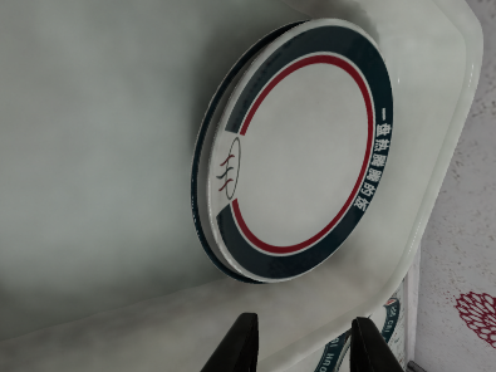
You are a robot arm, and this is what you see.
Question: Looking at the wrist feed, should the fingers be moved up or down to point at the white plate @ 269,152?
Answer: Up

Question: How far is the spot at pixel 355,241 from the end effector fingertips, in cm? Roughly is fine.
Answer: About 25 centimeters

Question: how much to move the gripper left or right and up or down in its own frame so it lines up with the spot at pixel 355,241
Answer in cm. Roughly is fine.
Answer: 5 centimeters right and 12 centimeters down

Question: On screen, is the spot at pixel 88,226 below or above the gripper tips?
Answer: Above

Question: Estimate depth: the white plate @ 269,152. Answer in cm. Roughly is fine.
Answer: About 19 centimeters

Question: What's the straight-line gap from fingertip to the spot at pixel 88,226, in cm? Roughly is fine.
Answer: About 12 centimeters

